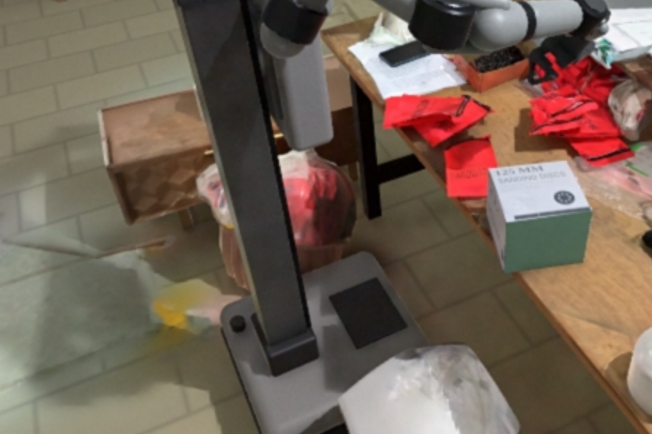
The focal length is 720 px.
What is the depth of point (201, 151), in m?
2.238
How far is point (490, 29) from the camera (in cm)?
101.0
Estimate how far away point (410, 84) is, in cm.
185.5
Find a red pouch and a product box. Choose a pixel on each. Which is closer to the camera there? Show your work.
Red pouch: at (477, 152), depth ~ 157.7 cm
Product box: at (548, 196), depth ~ 131.5 cm
Compare the depths: 131.5 < 157.7
Closer: product box
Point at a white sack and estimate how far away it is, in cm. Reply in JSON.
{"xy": [449, 423], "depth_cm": 149.3}
